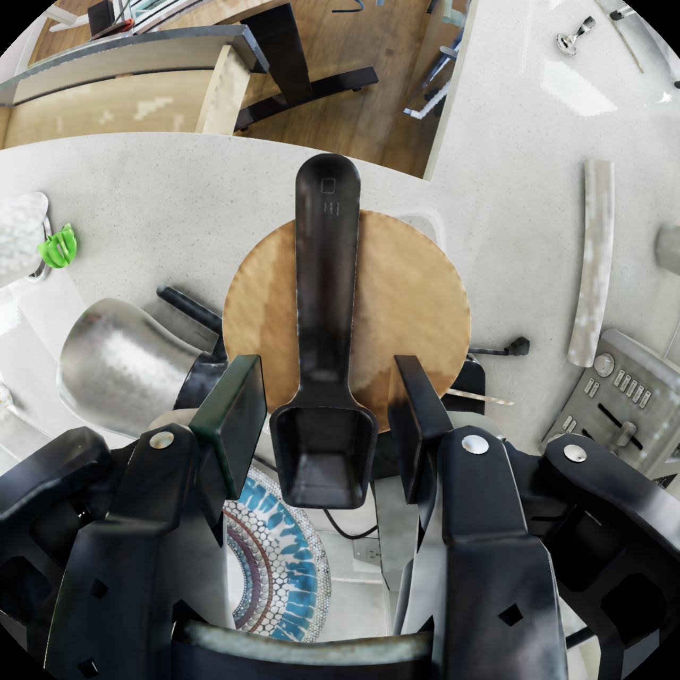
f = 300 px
Estimate the distance from the camera to the black utensil at x=326, y=211. About 10.8 cm.
What's the camera depth reading for the spot at pixel x=648, y=395? About 24.1 cm.
How far is the black power cord at x=515, y=350 from me, looking through this camera? About 34.5 cm.
